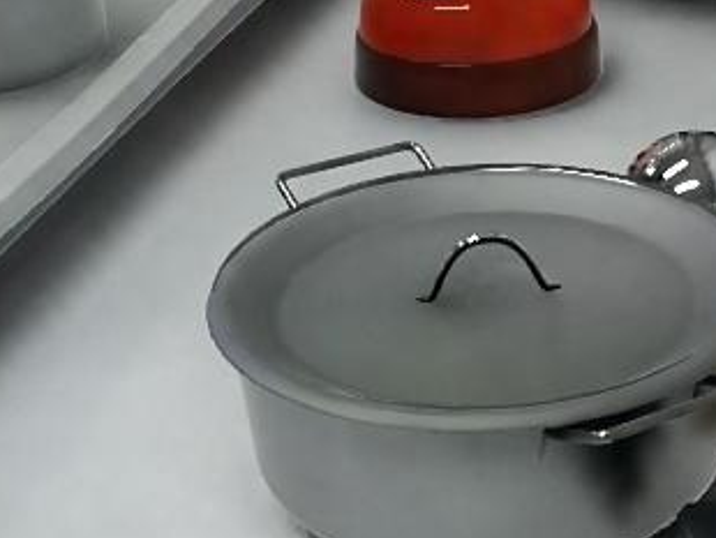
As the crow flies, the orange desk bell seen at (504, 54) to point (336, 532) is 21.0cm.
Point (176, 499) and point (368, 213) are 6.6cm apart.
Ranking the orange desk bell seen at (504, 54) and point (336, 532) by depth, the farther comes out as the orange desk bell seen at (504, 54).
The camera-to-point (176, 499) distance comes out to 35.1cm.
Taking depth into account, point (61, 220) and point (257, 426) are 15.2cm apart.
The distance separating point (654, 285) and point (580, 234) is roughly 2.6cm.
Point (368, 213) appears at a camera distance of 36.8cm.
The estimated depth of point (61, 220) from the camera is 46.7cm.
